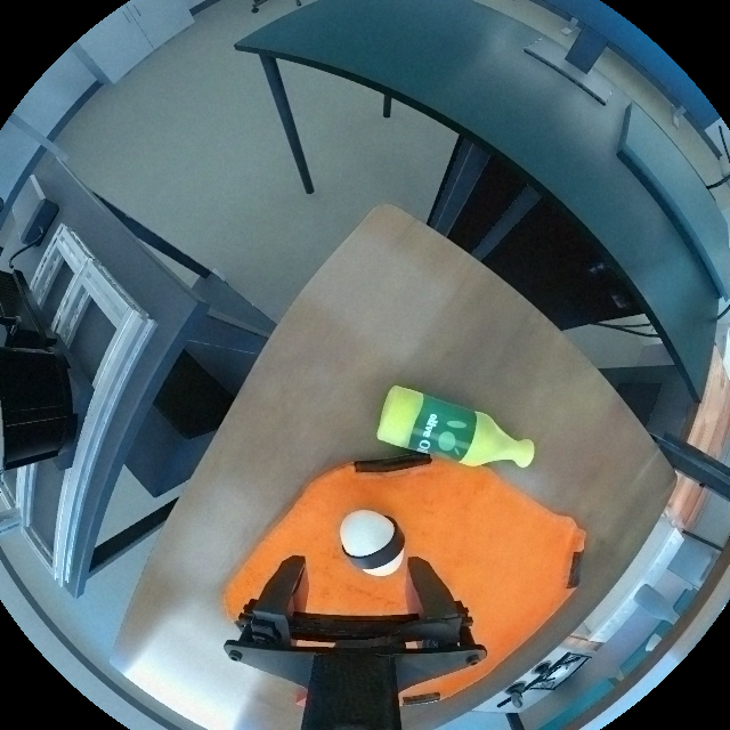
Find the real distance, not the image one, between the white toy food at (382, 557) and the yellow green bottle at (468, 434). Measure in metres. Between the white toy food at (382, 557) and the yellow green bottle at (468, 434), the distance is 0.089 m.
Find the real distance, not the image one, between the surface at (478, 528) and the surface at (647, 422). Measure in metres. Between the surface at (478, 528) and the surface at (647, 422), the distance is 0.695 m.
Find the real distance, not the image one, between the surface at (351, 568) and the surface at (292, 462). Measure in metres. Between the surface at (351, 568) and the surface at (292, 462), the distance is 0.094 m.
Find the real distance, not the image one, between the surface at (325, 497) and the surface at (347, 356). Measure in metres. Between the surface at (325, 497) and the surface at (347, 356), the distance is 0.098 m.
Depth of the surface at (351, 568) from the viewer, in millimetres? Relative to the camera, the surface at (351, 568) sits at a depth of 187 mm.
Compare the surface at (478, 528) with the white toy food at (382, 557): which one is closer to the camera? Between the surface at (478, 528) and the white toy food at (382, 557), the one that comes first in depth is the white toy food at (382, 557).
